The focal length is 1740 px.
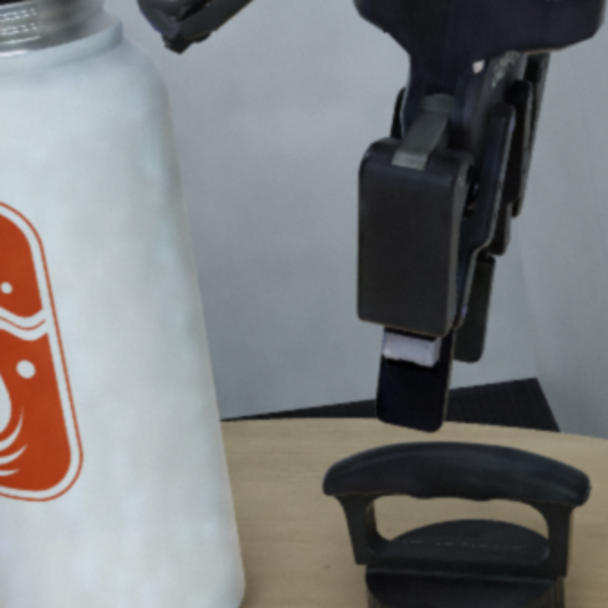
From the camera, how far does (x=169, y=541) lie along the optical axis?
586 millimetres

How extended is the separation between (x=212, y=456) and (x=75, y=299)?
0.281ft

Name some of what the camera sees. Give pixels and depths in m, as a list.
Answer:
- white flask (69, 268): 0.543 m

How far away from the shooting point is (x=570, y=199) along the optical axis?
183.0cm

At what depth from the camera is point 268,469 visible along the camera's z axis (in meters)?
0.730

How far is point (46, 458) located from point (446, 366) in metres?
0.135

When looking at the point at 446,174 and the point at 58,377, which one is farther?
the point at 58,377

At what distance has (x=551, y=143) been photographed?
6.243ft

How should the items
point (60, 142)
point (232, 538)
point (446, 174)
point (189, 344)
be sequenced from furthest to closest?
point (232, 538), point (189, 344), point (60, 142), point (446, 174)

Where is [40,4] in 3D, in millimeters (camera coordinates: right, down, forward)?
(-80, -91, 532)

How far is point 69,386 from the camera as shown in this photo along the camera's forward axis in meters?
0.556

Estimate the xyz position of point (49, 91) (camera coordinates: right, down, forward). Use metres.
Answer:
(-0.077, -0.064, 0.529)

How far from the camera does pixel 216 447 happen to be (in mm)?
603

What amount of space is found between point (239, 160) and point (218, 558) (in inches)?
65.58

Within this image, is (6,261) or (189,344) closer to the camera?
(6,261)

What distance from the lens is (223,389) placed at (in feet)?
7.750

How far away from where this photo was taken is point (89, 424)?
562 millimetres

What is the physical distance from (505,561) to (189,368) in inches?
4.93
